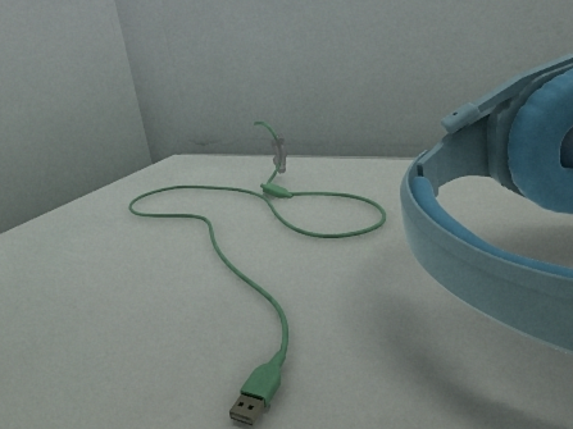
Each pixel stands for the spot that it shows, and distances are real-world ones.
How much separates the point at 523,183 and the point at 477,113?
0.159 feet

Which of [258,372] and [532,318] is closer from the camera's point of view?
[532,318]

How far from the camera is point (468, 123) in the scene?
291mm

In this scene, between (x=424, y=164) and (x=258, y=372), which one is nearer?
(x=258, y=372)

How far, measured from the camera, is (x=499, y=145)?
28.4cm

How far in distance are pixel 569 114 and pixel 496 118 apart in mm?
36

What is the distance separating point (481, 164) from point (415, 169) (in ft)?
0.208

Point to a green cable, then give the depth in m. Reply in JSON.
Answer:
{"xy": [245, 410], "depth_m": 0.215}

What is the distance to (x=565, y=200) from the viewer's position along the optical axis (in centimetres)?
28.0

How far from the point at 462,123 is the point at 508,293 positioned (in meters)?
0.131

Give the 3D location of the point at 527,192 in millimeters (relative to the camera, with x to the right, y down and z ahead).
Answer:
(140, -13, 281)

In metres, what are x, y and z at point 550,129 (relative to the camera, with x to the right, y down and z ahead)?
(0.142, -0.046, 0.259)

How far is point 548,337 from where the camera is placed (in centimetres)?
17.5

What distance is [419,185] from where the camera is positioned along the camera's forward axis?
24.4 centimetres

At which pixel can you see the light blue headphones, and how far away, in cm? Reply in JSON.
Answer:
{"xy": [569, 142], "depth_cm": 28.1}

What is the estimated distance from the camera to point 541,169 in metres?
0.270

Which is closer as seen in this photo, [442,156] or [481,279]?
[481,279]

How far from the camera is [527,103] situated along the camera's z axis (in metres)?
0.267

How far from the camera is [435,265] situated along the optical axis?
0.210 meters
